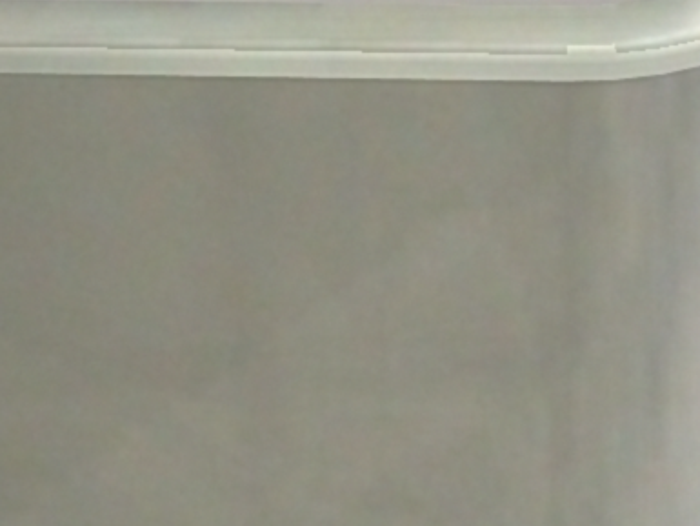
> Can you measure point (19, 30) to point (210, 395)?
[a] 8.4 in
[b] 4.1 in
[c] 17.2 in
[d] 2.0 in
d
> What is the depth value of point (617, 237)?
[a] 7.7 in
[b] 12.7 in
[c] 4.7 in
b
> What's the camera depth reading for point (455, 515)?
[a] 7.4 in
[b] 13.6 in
b
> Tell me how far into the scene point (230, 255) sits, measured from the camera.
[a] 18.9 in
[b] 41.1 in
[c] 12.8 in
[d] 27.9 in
c
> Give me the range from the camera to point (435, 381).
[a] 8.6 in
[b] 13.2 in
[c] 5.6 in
b
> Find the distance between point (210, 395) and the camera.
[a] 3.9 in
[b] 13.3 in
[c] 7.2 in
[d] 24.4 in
b
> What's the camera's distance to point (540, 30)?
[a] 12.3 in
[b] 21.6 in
a
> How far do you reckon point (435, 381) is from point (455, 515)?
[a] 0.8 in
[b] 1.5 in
a
